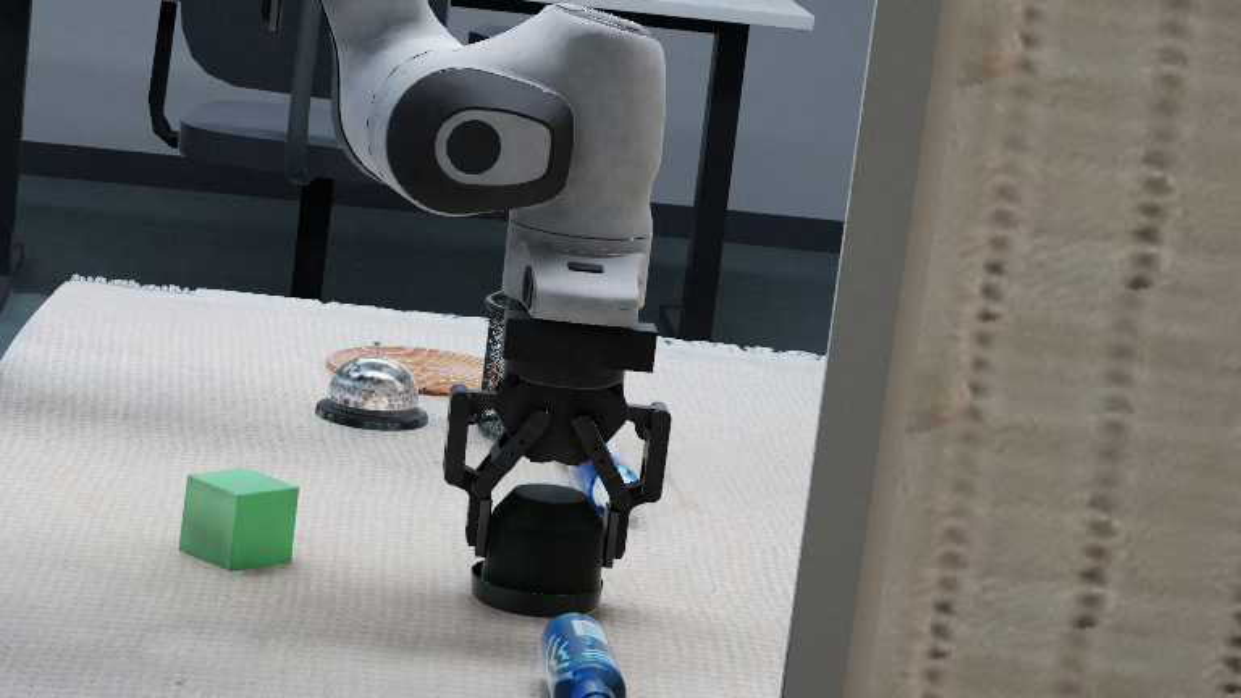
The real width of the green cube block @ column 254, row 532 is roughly 0.07 m.
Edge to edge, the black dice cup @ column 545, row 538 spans 0.07 m.
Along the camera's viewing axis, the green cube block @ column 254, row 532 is 2.05 m out.
